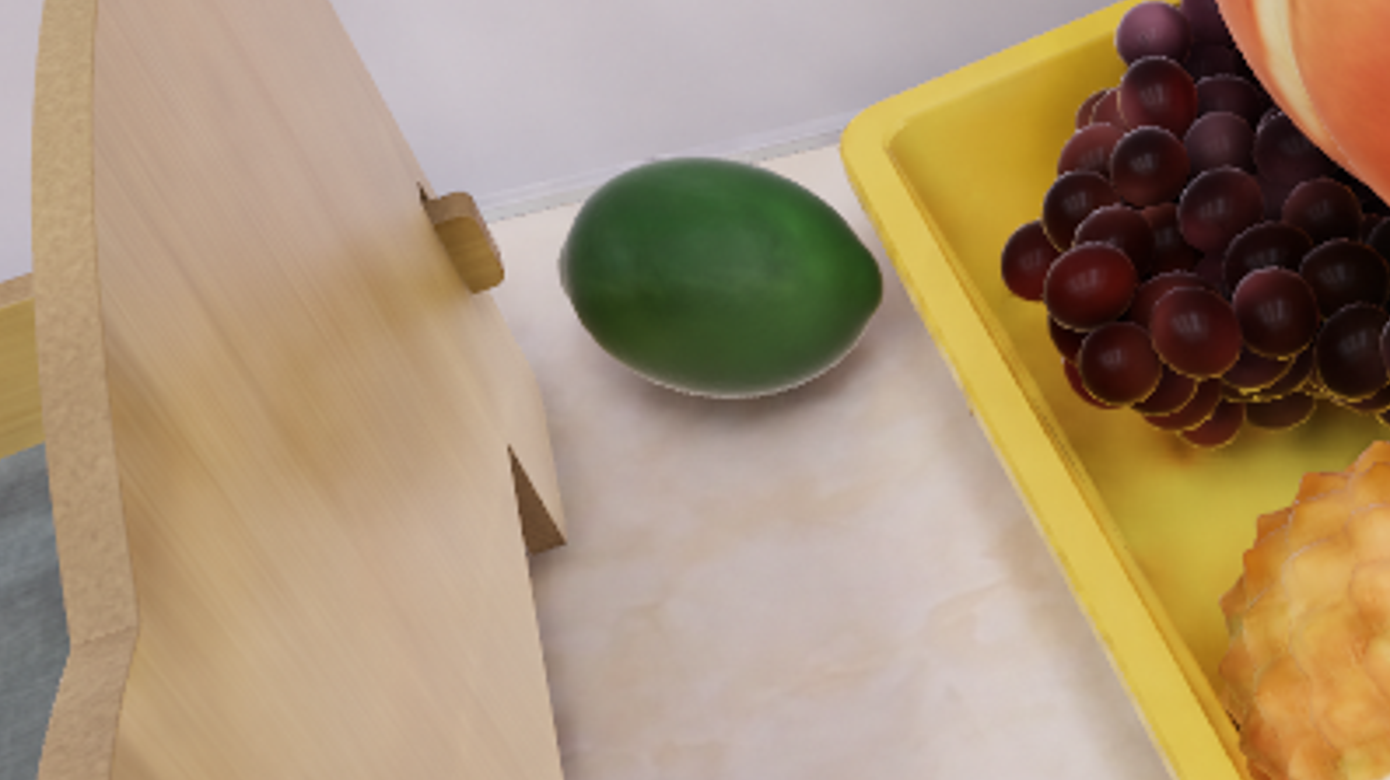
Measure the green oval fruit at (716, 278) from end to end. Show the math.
True size ≈ 7.9 cm
Endpoints: (580, 210), (854, 347)
Apparent size = √((854 - 580)² + (347 - 210)²) = 306 px
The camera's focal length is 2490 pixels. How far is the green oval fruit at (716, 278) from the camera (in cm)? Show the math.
Depth = focal length · true size / apparent size = 2490 · 7.9 / 306 = 64.3 cm
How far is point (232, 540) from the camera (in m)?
0.366
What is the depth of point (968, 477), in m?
0.636
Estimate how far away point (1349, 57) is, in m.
0.469
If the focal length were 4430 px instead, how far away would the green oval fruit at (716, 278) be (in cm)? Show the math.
Depth = focal length · true size / apparent size = 4430 · 7.9 / 306 = 114.4 cm
